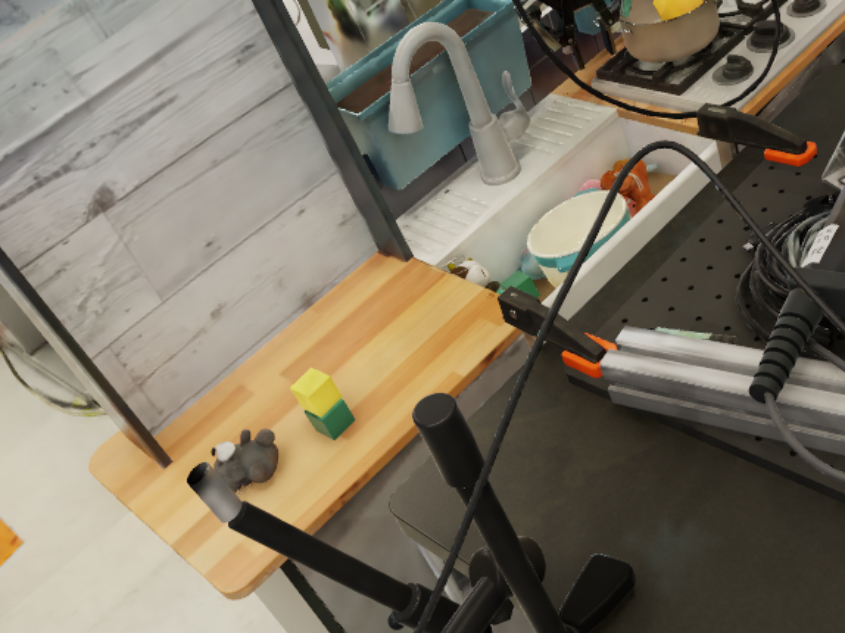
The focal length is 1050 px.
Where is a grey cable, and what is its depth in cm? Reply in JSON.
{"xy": [772, 405], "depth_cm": 60.2}
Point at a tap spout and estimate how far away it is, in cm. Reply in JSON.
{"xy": [407, 102], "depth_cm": 112.1}
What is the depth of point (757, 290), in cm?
75.1
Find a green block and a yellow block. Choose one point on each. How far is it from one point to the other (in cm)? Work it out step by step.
Green block: at (330, 429), depth: about 99.0 cm
Yellow block: at (324, 393), depth: about 97.9 cm
Gap in the image plane: about 3.4 cm
Depth gap = 99.0 - 97.9 = 1.1 cm
Total distance = sqrt(gap in the image plane^2 + depth gap^2) = sqrt(3.4^2 + 1.1^2) = 3.6 cm
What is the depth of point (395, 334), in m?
1.093
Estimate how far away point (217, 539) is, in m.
0.949
